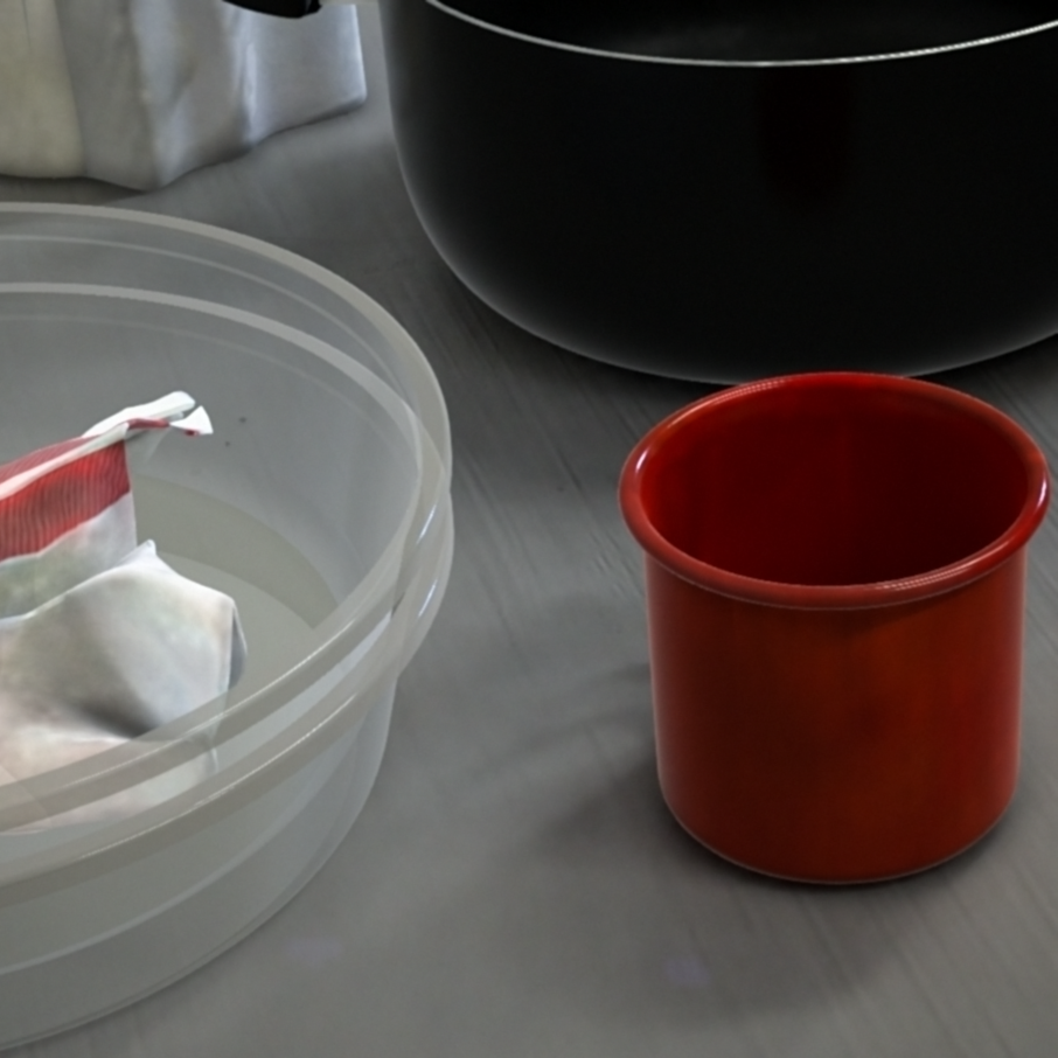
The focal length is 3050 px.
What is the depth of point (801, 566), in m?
0.705
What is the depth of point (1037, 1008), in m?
0.623
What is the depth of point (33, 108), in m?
0.975
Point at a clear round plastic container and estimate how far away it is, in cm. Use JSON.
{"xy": [53, 967], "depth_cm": 61.7}
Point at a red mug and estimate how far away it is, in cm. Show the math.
Pixel: (799, 526)
Opposite edges: (789, 879), (848, 372)
Size in pixels = √((848 - 789)² + (879 - 372)²) = 510 px
True size ≈ 11.4 cm
Depth = focal length · true size / size in pixels = 3050 · 11.4 / 510 = 68.2 cm
